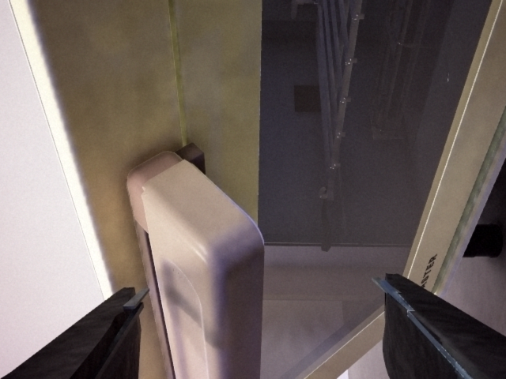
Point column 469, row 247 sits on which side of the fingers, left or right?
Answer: right
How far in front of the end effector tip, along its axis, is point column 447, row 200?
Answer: ~0.119 m
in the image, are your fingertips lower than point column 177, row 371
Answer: no
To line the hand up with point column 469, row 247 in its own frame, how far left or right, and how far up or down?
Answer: 0.113 m to the right, 0.083 m down
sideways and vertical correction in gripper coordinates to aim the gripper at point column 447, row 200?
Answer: 0.077 m to the right, 0.029 m down
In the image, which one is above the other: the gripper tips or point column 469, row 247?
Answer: point column 469, row 247
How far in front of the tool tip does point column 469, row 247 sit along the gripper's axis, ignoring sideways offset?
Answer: ~0.183 m
